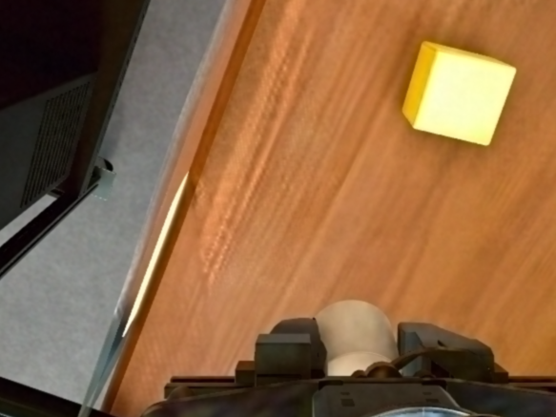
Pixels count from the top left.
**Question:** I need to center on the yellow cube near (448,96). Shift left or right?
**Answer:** Right.

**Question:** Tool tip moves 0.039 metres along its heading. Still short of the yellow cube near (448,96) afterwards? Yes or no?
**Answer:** No.

